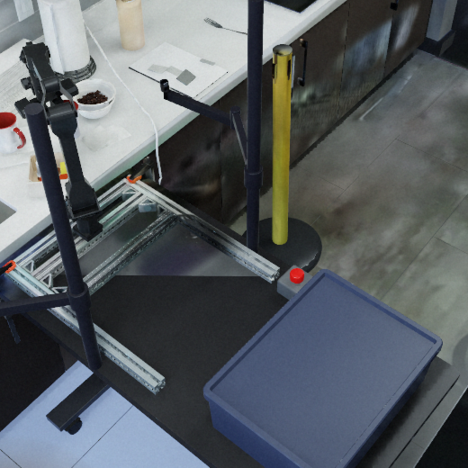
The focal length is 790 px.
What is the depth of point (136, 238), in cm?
229.7
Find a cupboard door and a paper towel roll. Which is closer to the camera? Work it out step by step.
Cupboard door: at (370, 41), depth: about 372.2 cm
Paper towel roll: at (68, 40), depth: about 269.6 cm
Depths: 269.6 < 372.2
Closer to the camera: paper towel roll
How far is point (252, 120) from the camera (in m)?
1.920
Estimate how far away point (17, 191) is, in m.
2.432
